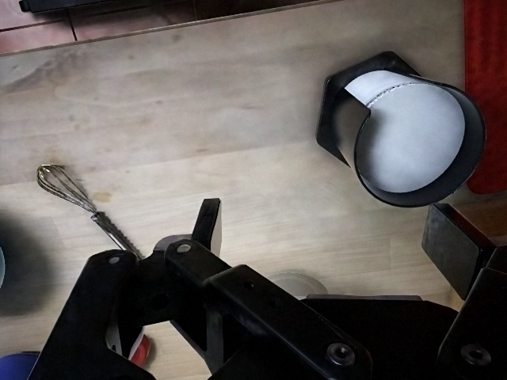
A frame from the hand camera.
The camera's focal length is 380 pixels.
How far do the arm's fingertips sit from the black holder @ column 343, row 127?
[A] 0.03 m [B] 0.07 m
[B]
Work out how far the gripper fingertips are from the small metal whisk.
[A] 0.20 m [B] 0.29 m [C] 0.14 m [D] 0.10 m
[A]
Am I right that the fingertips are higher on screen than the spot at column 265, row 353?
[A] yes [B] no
[A]
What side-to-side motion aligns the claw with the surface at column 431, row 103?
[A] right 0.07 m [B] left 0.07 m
[A]
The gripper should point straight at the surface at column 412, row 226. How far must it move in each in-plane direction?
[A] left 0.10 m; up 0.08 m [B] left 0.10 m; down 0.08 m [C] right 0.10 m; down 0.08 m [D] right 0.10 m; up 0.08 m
[C]
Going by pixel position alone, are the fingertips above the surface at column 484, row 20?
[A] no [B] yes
[A]
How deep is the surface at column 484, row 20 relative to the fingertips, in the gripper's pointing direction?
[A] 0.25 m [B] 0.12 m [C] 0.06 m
[B]
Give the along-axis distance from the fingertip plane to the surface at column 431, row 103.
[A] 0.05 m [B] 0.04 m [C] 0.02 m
[A]
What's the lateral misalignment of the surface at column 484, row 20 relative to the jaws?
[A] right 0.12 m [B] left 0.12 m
[A]
